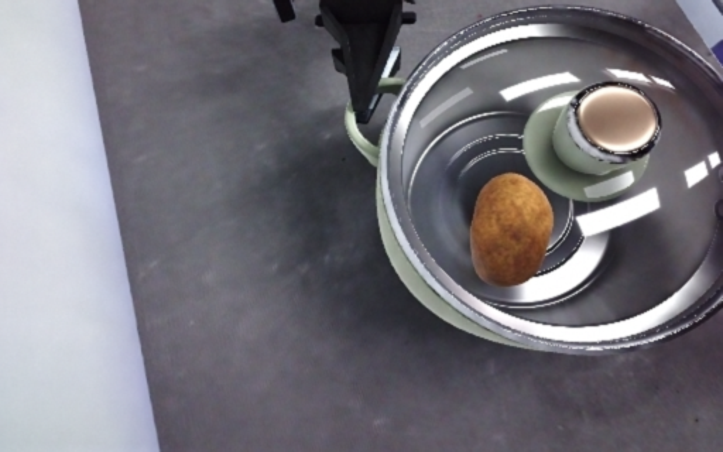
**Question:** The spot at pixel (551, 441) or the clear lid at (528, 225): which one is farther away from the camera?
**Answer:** The spot at pixel (551, 441).

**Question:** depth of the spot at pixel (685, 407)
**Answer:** 34.8 cm.

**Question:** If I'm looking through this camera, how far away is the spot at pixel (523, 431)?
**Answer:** 35.0 cm.

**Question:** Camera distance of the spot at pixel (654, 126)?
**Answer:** 17.0 cm.

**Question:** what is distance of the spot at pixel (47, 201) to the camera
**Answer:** 33.4 cm.

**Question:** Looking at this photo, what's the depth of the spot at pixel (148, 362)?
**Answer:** 38.1 cm.

